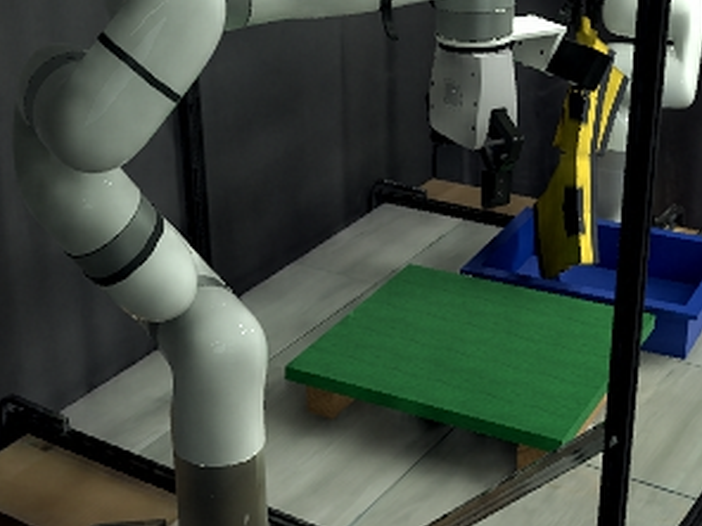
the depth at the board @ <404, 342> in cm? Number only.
169

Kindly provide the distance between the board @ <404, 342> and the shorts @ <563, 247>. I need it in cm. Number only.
33

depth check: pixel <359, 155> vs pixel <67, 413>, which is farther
pixel <359, 155>

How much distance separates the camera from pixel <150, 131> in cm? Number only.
104

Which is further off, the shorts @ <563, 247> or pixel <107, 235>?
shorts @ <563, 247>

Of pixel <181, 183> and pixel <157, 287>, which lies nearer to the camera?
pixel <157, 287>

